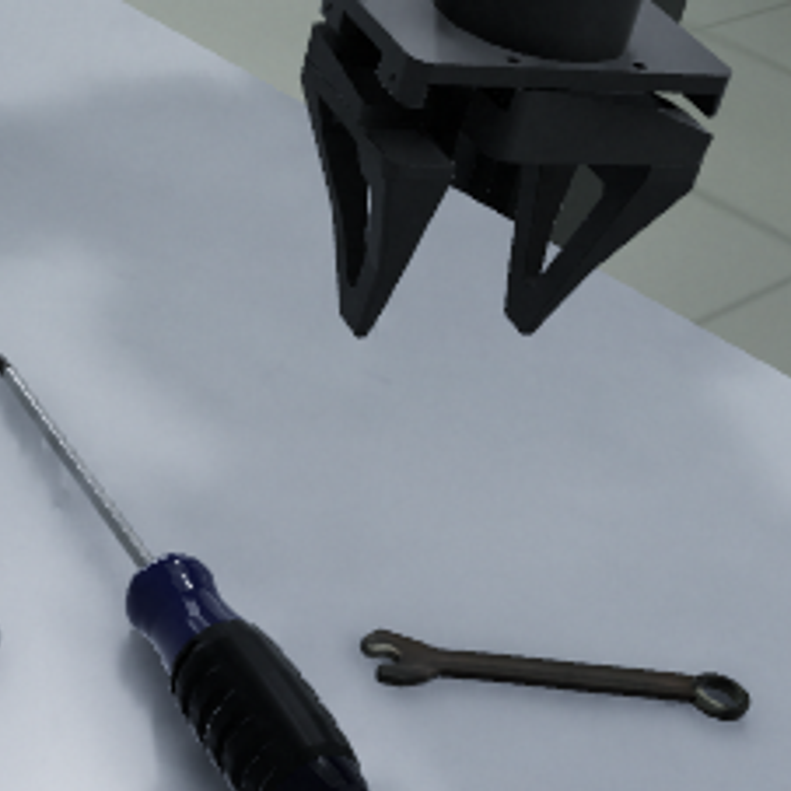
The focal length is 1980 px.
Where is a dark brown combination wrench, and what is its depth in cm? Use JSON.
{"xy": [407, 652], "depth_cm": 62.6}
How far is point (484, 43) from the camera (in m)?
0.534
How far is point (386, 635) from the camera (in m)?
0.631
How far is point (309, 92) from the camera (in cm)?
57.6
